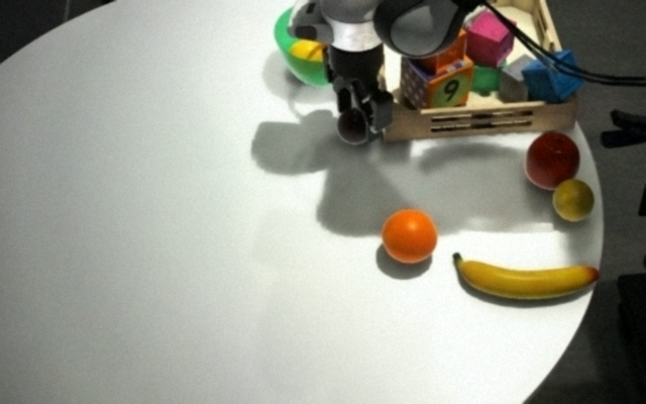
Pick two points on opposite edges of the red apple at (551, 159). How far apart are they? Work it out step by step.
Real span ~ 7.6 cm
Opposite edges: (527, 173), (576, 146)
Span in pixels = sqrt((576 - 527)**2 + (173 - 146)**2) = 56 px
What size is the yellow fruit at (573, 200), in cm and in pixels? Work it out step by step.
Real span ~ 5.7 cm
Opposite edges: (573, 179), (573, 221)
Span in pixels = 221 - 179 = 42 px
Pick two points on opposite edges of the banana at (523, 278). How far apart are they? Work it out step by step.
Real span ~ 15.8 cm
Opposite edges: (461, 272), (587, 285)
Span in pixels = sqrt((587 - 461)**2 + (285 - 272)**2) = 127 px
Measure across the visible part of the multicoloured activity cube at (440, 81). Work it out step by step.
Real span ~ 10.9 cm
Opposite edges: (399, 83), (471, 81)
Span in pixels = sqrt((471 - 399)**2 + (83 - 81)**2) = 72 px
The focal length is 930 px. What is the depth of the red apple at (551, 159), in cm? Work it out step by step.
Distance from the camera = focal length * real span / span in pixels = 930 * 7.6 / 56 = 126.2 cm
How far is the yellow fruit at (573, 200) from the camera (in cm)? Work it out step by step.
Distance from the camera = focal length * real span / span in pixels = 930 * 5.7 / 42 = 126.2 cm
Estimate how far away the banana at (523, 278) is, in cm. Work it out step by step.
Distance from the camera = focal length * real span / span in pixels = 930 * 15.8 / 127 = 115.7 cm
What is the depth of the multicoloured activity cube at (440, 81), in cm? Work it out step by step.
Distance from the camera = focal length * real span / span in pixels = 930 * 10.9 / 72 = 140.8 cm
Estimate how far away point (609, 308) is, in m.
2.052
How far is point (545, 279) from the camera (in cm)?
116.8
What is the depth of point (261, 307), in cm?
120.1
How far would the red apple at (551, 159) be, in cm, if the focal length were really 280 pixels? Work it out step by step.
Distance from the camera = focal length * real span / span in pixels = 280 * 7.6 / 56 = 38.0 cm
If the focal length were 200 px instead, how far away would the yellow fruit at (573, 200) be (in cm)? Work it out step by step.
Distance from the camera = focal length * real span / span in pixels = 200 * 5.7 / 42 = 27.1 cm
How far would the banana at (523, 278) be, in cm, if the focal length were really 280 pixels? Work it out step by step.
Distance from the camera = focal length * real span / span in pixels = 280 * 15.8 / 127 = 34.8 cm
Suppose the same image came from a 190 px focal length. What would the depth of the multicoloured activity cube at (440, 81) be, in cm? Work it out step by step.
Distance from the camera = focal length * real span / span in pixels = 190 * 10.9 / 72 = 28.8 cm
